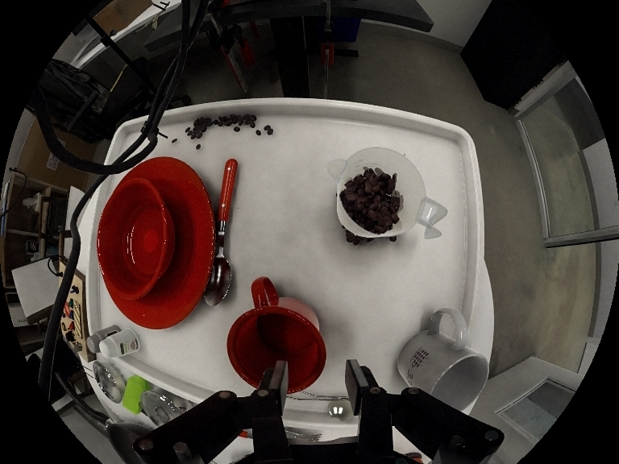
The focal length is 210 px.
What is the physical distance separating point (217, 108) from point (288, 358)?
35.8cm

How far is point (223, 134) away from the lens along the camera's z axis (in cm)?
28.1

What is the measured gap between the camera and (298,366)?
20.1cm

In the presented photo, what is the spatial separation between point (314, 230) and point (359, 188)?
2.96 inches

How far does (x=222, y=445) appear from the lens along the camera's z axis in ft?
0.189

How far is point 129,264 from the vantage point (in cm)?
25.2

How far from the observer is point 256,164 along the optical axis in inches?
10.71

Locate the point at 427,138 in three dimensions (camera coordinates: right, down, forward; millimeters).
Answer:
(178, -140, 268)

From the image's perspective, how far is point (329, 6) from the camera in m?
0.210

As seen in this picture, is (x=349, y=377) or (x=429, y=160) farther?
(x=429, y=160)

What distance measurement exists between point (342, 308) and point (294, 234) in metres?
0.108

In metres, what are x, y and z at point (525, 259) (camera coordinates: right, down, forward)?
(1.457, 0.188, 0.914)

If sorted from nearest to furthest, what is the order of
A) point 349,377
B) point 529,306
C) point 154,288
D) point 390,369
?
1. point 349,377
2. point 390,369
3. point 154,288
4. point 529,306

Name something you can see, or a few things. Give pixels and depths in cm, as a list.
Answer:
- white mug (429, 356): 17.6 cm
- red bowl (121, 255): 24.7 cm
- clear container (406, 183): 20.1 cm
- red mug (290, 336): 24.1 cm
- spoon (221, 275): 25.3 cm

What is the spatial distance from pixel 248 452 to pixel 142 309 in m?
0.305

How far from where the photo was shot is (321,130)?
0.902ft

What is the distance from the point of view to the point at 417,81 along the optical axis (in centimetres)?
109.5

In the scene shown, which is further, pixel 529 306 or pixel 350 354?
pixel 529 306
